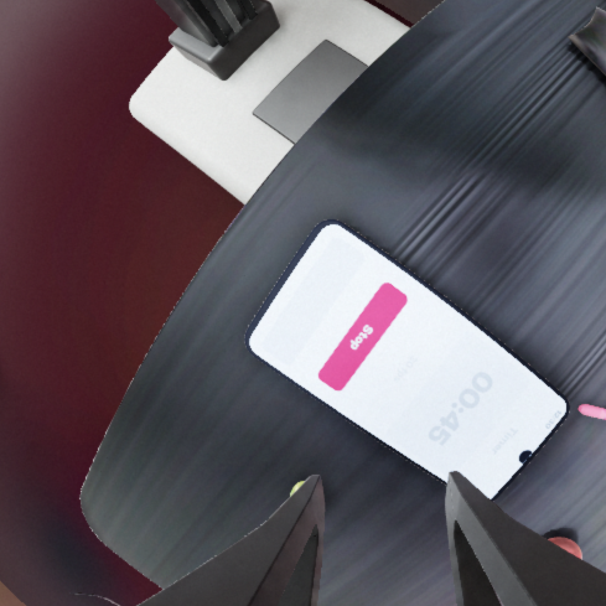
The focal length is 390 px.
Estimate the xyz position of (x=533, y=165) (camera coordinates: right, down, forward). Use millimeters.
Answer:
(101, -67, 149)

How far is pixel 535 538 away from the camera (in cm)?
5.3

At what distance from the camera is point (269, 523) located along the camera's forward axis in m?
0.07

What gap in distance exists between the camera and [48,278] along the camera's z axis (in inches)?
39.55

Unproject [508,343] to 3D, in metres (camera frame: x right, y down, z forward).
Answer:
(0.092, 0.017, 0.157)

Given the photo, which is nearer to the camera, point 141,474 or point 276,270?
point 276,270

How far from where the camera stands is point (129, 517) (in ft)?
0.67

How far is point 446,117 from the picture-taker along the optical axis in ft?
0.51

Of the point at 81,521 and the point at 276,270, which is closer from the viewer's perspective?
the point at 276,270

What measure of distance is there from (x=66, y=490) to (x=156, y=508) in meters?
1.27

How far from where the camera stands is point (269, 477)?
184 millimetres

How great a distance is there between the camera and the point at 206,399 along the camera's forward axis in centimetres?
18.6

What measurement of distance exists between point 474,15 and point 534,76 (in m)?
0.04

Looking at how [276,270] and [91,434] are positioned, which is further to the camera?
[91,434]

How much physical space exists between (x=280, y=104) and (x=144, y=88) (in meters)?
0.31

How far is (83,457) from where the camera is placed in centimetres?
104.7

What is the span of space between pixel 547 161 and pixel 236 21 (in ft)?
1.99
